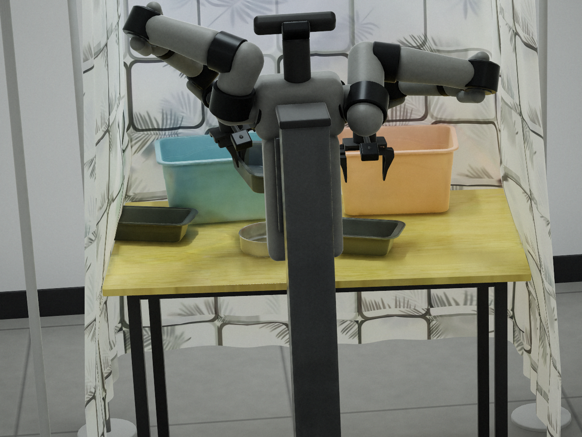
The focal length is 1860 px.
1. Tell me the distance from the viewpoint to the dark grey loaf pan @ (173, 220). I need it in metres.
4.69
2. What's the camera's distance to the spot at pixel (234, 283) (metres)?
4.34
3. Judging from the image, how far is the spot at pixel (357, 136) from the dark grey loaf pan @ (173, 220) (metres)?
0.56
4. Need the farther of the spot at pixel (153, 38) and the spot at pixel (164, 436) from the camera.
spot at pixel (164, 436)
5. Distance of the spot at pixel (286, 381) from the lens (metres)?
5.61
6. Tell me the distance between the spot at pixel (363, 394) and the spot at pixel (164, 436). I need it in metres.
0.71
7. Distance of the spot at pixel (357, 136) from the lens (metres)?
4.45
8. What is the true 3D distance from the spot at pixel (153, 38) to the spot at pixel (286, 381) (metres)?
1.79
